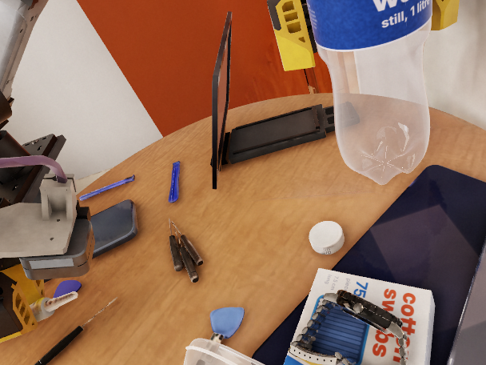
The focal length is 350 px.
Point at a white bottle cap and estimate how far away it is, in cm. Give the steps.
Pixel: (324, 231)
Opposite edges: (309, 237), (344, 237)
Apparent size = 344 - 309 = 35 px
Actual size ≈ 3.1 cm
Depth = focal length · actual size / apparent size = 350 · 3.1 / 35 = 31.0 cm
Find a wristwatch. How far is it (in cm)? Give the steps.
Pixel: (378, 315)
Opposite edges: (309, 320), (407, 352)
Apparent size = √((407 - 309)² + (352 - 320)²) = 103 px
Actual size ≈ 5.8 cm
Depth = focal length · actual size / apparent size = 350 · 5.8 / 103 = 19.7 cm
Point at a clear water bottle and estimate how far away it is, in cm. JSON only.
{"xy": [366, 69], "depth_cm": 24.8}
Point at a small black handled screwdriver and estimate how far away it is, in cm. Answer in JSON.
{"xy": [56, 351], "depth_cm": 30.4}
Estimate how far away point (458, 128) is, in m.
0.374
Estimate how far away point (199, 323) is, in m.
0.291
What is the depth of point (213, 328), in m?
0.281
